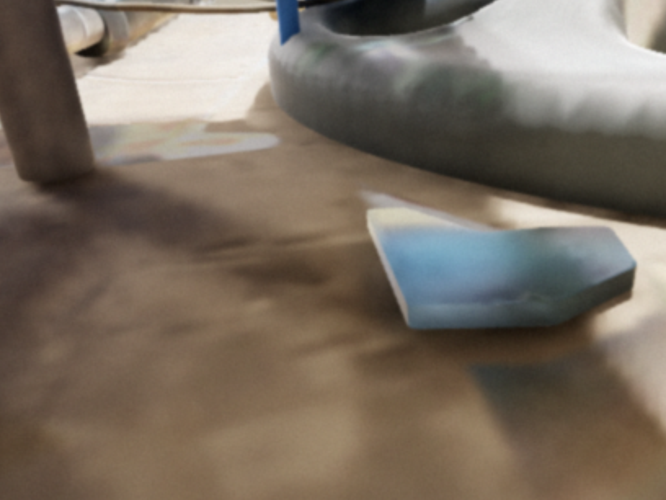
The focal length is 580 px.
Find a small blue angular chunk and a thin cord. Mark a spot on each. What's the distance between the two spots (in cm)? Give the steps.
Small blue angular chunk: pixel (441, 267), depth: about 11.1 cm
Thin cord: pixel (121, 8), depth: about 30.6 cm
Offset across the image: about 19.2 cm
Depth offset = 30.6 - 11.1 = 19.5 cm
Distance = sqrt(offset across the image^2 + depth offset^2) = sqrt(19.2^2 + 19.5^2) = 27.4 cm
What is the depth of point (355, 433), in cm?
8.1
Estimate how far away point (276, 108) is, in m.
0.250
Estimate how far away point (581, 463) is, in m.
0.075
